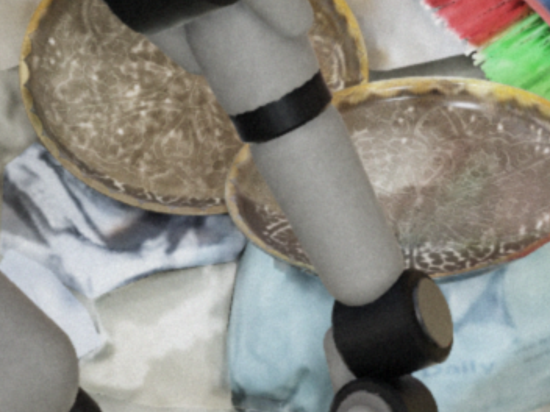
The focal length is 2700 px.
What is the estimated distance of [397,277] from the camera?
1697 millimetres

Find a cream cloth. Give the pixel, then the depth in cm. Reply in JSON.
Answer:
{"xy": [157, 367], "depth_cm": 196.2}

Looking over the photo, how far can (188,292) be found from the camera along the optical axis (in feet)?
6.572

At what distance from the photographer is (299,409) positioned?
190.0 cm

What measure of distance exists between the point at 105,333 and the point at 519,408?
310mm

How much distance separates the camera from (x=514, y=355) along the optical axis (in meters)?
1.908

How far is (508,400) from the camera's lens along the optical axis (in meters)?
1.910

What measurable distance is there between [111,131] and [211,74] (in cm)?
43.3

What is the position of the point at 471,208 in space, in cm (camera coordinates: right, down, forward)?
(14.3, 0.2, 196.6)

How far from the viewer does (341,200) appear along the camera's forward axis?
65.81 inches

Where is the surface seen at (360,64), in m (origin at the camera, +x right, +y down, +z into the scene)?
(0.066, -0.109, 2.090)

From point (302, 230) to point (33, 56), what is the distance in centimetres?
47.2

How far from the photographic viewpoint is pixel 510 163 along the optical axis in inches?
78.95

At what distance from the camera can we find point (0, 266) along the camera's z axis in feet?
6.588
